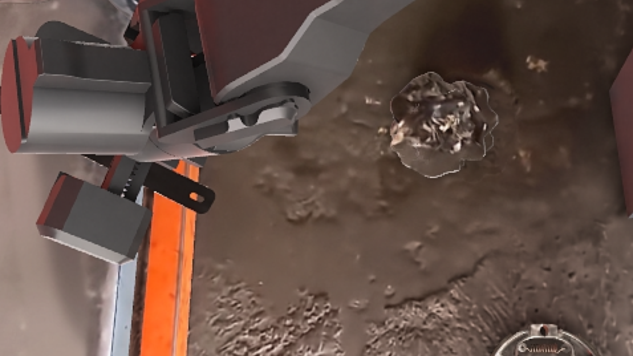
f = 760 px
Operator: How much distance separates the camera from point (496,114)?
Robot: 80.9 centimetres
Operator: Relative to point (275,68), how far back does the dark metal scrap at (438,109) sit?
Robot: 44.6 centimetres
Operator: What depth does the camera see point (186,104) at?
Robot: 37.3 centimetres
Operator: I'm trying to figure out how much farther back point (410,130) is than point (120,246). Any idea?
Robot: 30.5 centimetres
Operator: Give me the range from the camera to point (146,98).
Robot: 38.4 centimetres
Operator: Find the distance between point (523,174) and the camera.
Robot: 79.4 centimetres
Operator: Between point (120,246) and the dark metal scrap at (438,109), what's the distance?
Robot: 40.5 centimetres
